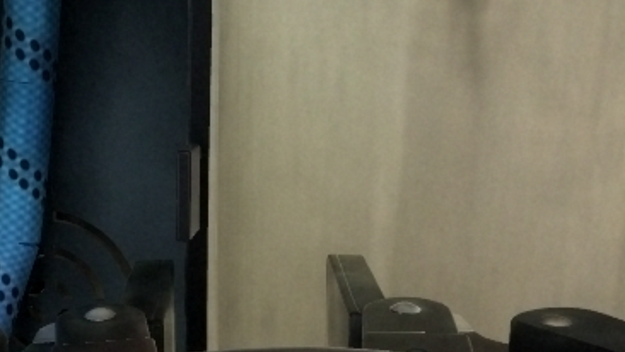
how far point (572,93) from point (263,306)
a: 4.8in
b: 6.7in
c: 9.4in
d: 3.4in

d

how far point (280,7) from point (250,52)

0.5in.

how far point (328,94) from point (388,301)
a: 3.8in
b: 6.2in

a

